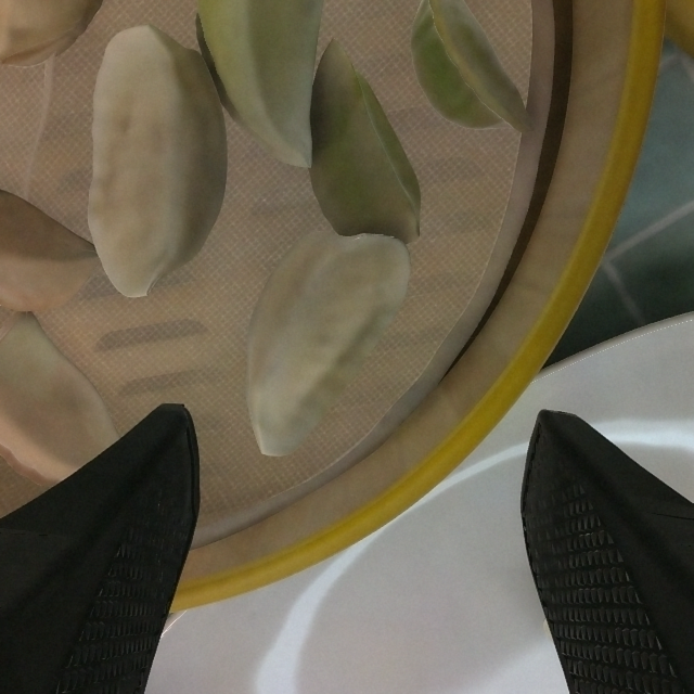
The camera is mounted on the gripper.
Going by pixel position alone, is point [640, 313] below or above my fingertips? Above.
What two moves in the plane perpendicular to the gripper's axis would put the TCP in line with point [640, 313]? 0.088 m to the right and 0.015 m down.
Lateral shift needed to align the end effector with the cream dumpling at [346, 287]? 0.002 m to the left.
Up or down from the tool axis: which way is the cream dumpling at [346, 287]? Up.
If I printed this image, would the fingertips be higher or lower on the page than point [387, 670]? Higher.
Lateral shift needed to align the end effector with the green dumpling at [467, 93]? 0.026 m to the right.
